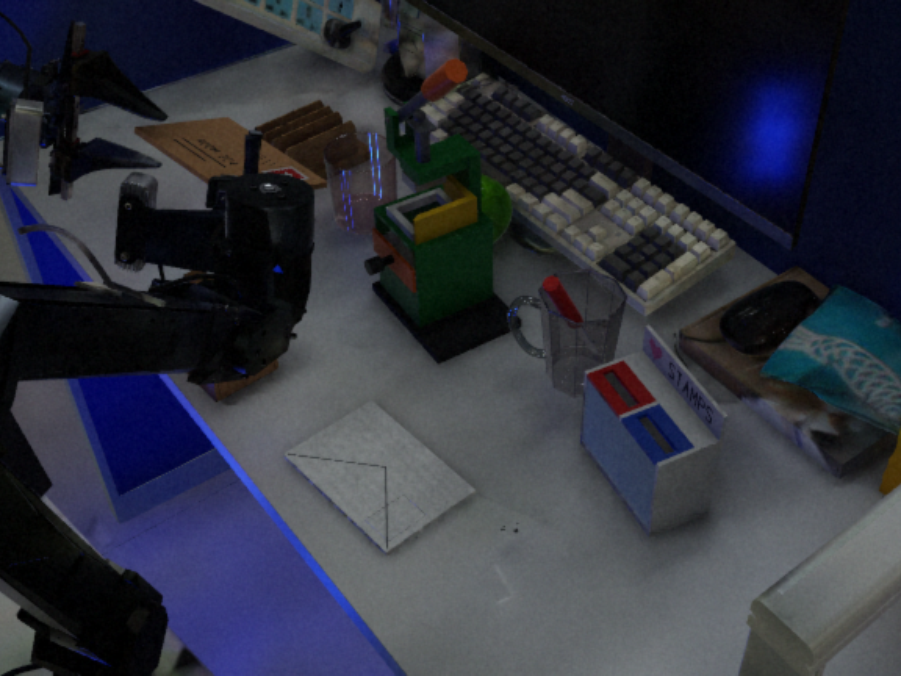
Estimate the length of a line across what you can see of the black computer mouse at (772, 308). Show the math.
Actual size ≈ 10.0 cm
Edges: (733, 348), (800, 281)
Apparent size = √((800 - 733)² + (348 - 281)²) = 95 px
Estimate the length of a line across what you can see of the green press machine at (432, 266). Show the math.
Actual size ≈ 25.5 cm
Edges: (404, 101), (448, 359)
Apparent size = √((448 - 404)² + (359 - 101)²) = 262 px
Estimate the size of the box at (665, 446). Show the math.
Actual size ≈ 15.6 cm
Edges: (604, 364), (709, 506)
Apparent size = √((709 - 604)² + (506 - 364)²) = 177 px
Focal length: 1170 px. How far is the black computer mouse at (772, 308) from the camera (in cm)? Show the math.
Depth = focal length × actual size / apparent size = 1170 × 10.0 / 95 = 123.2 cm
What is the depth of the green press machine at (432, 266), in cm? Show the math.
Depth = focal length × actual size / apparent size = 1170 × 25.5 / 262 = 113.9 cm
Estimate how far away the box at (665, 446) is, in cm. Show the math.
Depth = focal length × actual size / apparent size = 1170 × 15.6 / 177 = 103.1 cm
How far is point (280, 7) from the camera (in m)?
1.439
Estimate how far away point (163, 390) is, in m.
1.795
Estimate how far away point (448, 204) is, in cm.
112.8
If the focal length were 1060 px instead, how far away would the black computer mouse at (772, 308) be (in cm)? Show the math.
Depth = focal length × actual size / apparent size = 1060 × 10.0 / 95 = 111.6 cm
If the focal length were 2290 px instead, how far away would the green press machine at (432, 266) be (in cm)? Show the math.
Depth = focal length × actual size / apparent size = 2290 × 25.5 / 262 = 222.9 cm
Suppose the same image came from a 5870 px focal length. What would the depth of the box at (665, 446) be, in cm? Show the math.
Depth = focal length × actual size / apparent size = 5870 × 15.6 / 177 = 517.4 cm
